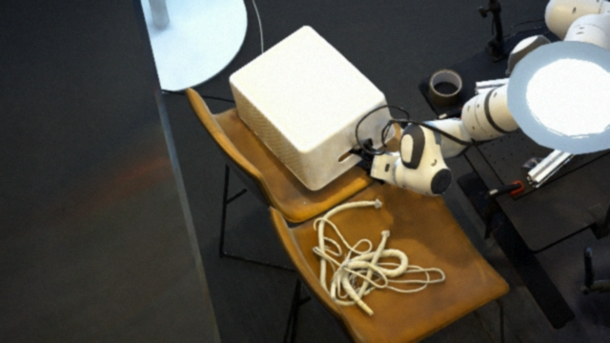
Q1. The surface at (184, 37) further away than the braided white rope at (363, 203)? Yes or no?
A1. yes

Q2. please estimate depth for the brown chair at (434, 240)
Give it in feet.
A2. 11.7 ft

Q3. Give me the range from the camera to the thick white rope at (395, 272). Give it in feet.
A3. 11.5 ft

